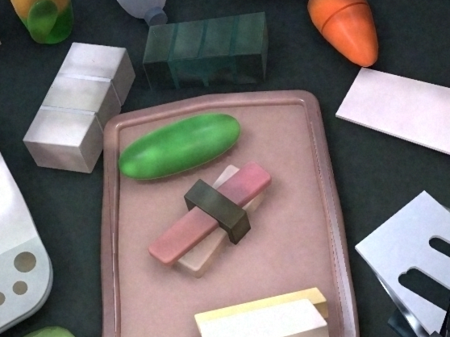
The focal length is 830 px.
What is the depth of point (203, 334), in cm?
46.2
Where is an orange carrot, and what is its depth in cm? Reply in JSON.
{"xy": [346, 0], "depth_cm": 59.9}
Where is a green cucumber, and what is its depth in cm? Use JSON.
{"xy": [207, 142], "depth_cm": 54.6}
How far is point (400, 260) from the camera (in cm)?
35.4
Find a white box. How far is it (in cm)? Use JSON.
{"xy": [72, 119], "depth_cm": 57.0}
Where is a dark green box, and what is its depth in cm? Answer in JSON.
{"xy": [204, 45], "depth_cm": 59.5}
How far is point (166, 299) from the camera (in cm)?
51.2
